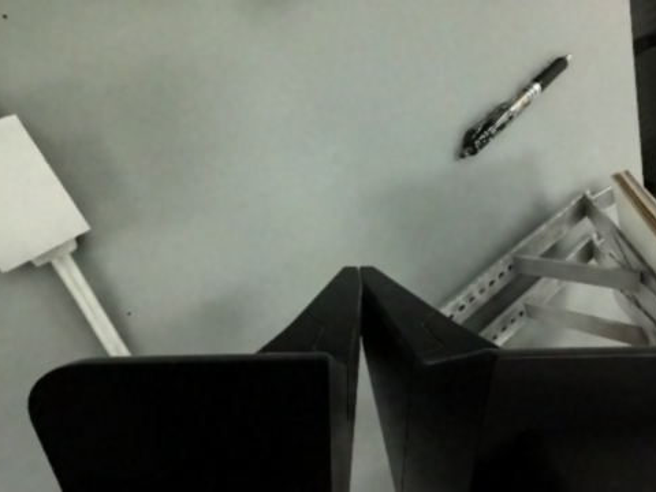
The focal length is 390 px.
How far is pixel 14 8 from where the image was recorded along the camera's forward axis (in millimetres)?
146

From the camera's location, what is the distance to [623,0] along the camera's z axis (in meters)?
0.343

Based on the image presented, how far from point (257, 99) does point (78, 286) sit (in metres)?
0.117

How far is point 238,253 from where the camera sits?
0.655 feet

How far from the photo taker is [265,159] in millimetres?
200

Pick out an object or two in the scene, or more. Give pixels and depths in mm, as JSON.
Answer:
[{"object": "white cord switch", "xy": [8, 215], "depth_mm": 132}, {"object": "black pen", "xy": [483, 134], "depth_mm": 261}]

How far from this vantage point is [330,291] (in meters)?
0.087

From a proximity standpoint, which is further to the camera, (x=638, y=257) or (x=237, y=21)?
(x=638, y=257)

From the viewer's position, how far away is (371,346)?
0.089m

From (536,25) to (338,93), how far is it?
18.8cm

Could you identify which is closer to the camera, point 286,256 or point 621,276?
point 286,256

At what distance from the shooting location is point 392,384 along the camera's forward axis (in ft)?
0.235

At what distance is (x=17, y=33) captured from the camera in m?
0.147

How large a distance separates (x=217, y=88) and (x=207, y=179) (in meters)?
0.044

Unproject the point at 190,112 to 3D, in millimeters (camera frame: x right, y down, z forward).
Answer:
(-64, -62, 180)

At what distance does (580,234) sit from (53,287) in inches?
15.81

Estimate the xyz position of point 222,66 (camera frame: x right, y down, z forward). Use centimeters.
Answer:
(-5.0, -8.5, 18.4)
